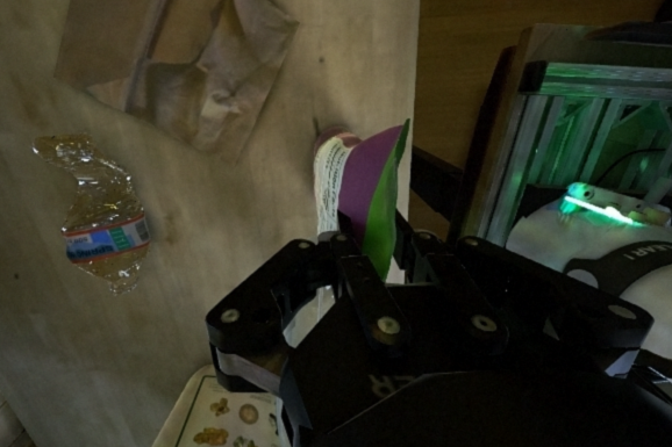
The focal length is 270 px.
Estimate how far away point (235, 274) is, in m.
0.363
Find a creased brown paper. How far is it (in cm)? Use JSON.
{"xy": [171, 6], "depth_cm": 25.5}
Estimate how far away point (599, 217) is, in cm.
33.3
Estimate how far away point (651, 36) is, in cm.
32.1
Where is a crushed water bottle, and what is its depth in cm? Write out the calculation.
Location: (111, 221)
Opposite edges: (72, 133), (125, 293)
Span in pixels = √((125 − 72)² + (293 − 133)²) = 169 px
True span ≈ 18.3 cm
Depth = focal length × true span ÷ span in pixels = 270 × 18.3 ÷ 169 = 29.2 cm
